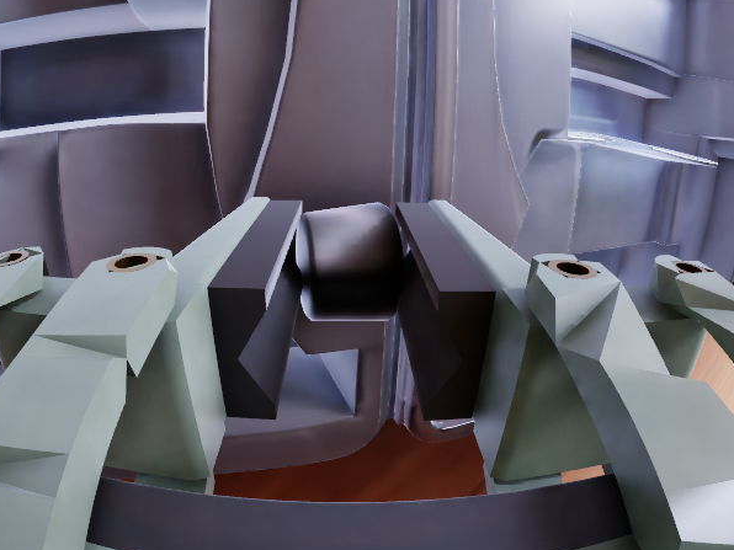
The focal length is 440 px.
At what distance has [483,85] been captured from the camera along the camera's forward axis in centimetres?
11.9

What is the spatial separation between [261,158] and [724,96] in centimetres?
26.6

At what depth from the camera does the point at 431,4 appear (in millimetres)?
103

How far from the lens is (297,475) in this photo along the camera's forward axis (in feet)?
0.89

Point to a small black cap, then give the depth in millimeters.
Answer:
[351,254], 90 millimeters

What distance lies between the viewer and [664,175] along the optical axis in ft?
0.71

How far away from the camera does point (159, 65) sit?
0.15 meters

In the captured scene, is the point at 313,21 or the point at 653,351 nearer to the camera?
the point at 653,351

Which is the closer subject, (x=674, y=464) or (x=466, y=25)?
(x=674, y=464)

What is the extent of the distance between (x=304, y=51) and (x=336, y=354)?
10.2cm

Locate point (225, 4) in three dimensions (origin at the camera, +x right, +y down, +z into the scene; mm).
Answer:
(-36, -69, 92)

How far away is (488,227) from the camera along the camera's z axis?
0.14 meters

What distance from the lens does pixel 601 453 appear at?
5.2 centimetres

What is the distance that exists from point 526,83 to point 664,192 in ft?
0.49

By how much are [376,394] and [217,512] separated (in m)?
0.13

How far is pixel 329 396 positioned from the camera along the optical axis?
154 mm

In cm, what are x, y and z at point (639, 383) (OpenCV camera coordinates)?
(1.9, 0.8, 2.6)

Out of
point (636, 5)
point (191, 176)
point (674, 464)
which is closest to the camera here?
point (674, 464)
